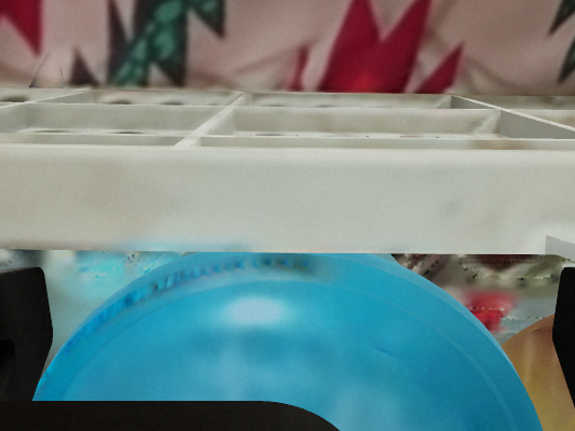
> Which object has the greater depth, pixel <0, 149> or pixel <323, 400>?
pixel <323, 400>
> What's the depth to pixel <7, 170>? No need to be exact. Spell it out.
three inches
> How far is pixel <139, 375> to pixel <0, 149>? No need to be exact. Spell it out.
two inches
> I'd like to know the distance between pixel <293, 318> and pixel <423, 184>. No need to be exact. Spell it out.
two inches
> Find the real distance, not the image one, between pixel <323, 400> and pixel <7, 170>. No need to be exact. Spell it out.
three inches
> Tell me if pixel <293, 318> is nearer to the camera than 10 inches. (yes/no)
yes
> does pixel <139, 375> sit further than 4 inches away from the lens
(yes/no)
yes
